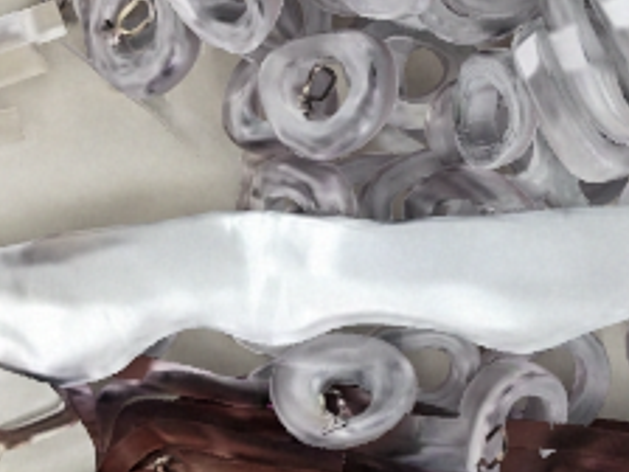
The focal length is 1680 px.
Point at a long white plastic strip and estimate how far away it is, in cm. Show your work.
Location: (57, 290)
Endpoints: (263, 211), (273, 344)
Span in the image = sqrt((273 - 263)**2 + (344 - 211)**2) = 133 px
Physical span ~ 9.0 cm
Depth = focal length * physical span / span in the image = 1680 * 9.0 / 133 = 113.7 cm
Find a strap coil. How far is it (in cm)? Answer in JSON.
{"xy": [169, 68], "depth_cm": 110.0}
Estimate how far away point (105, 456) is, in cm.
118.0
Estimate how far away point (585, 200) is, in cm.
107.3
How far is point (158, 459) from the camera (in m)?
1.147
